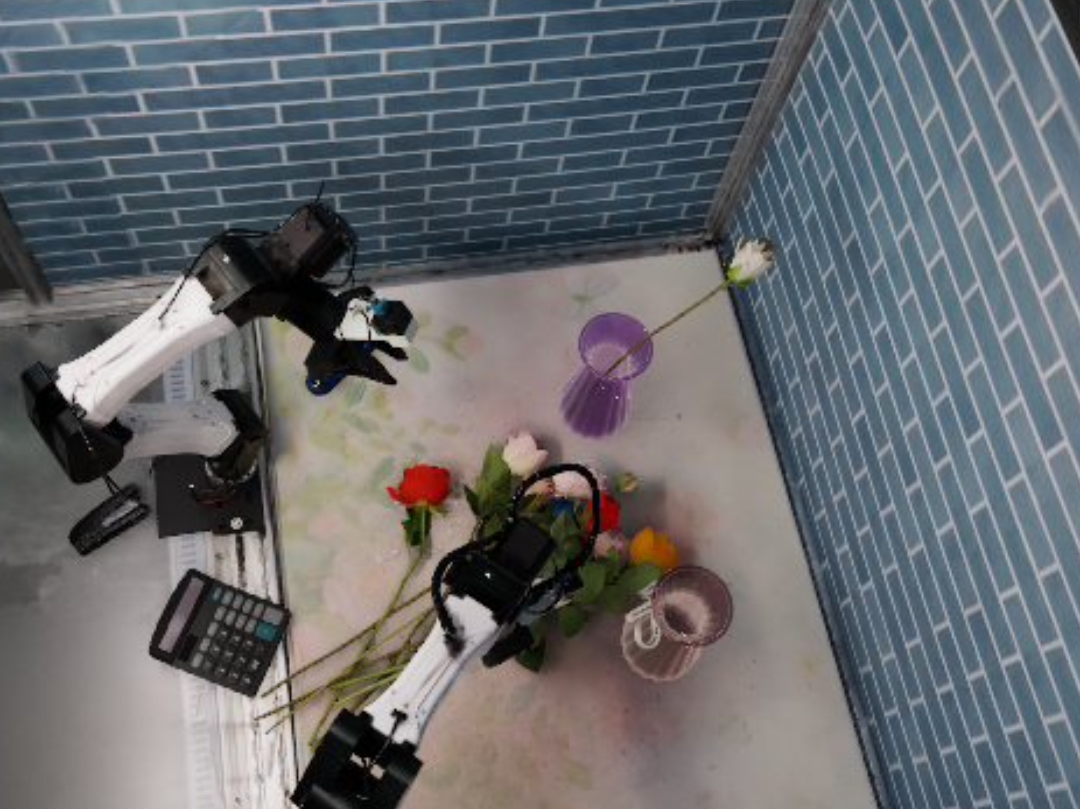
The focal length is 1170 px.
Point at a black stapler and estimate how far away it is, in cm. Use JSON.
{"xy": [92, 523], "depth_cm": 152.6}
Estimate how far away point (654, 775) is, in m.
1.49
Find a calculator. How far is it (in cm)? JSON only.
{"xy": [220, 649], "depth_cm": 147.7}
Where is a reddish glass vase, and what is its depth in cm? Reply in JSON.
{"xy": [668, 635], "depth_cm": 134.9}
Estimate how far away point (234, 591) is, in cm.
151.1
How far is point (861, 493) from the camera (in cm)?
149.0
